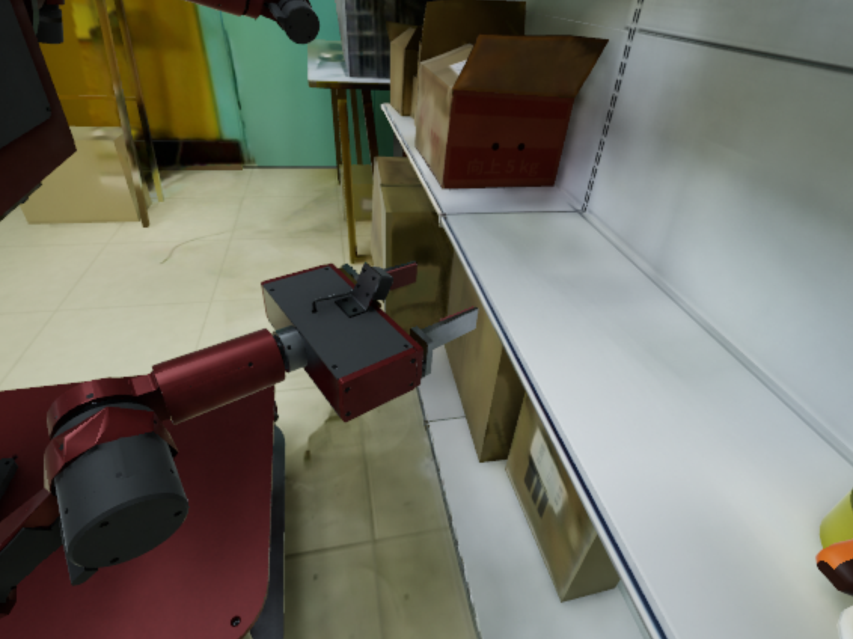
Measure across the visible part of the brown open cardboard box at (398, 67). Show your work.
Physical size ≈ 25.6 cm
Edges: (394, 108), (404, 24)
Size in pixels = √((404 − 394)² + (108 − 24)²) = 85 px
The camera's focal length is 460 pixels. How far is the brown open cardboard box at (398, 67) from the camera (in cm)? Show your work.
Distance = focal length × physical size ÷ size in pixels = 460 × 25.6 ÷ 85 = 138.5 cm
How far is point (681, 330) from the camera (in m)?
0.603
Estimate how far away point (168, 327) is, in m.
1.582
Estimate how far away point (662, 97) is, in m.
0.684
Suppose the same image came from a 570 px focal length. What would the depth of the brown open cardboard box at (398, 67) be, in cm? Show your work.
Distance = focal length × physical size ÷ size in pixels = 570 × 25.6 ÷ 85 = 171.7 cm
